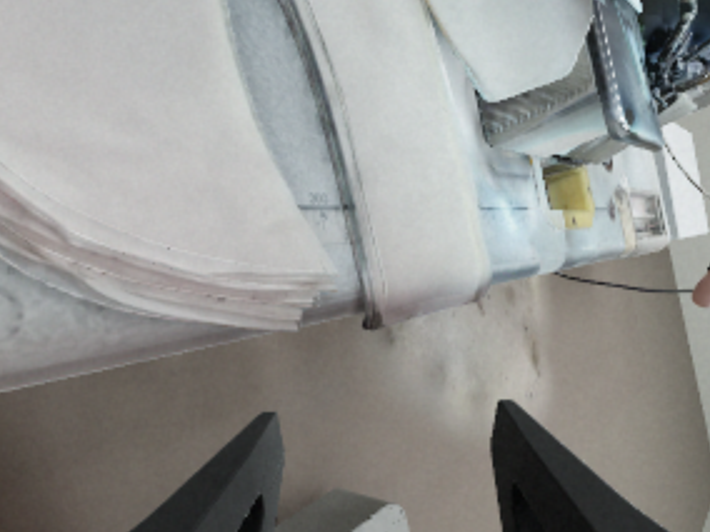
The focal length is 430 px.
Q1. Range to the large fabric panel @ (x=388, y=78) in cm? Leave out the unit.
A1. 26.9

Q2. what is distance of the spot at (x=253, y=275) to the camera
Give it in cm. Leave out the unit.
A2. 19.0

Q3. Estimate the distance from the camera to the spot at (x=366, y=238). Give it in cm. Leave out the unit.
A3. 23.4

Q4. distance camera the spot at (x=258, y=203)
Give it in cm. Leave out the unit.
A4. 19.7

